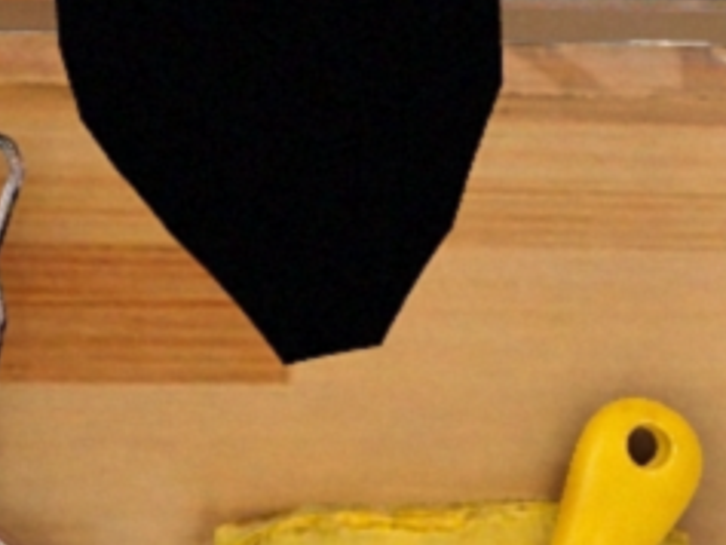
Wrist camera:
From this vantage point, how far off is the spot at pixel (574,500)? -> That's 10.2 inches.
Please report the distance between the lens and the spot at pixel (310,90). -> Looks like 0.8 inches.
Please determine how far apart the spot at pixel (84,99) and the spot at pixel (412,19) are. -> I get 0.2 inches.
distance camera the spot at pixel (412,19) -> 0.8 inches from the camera.
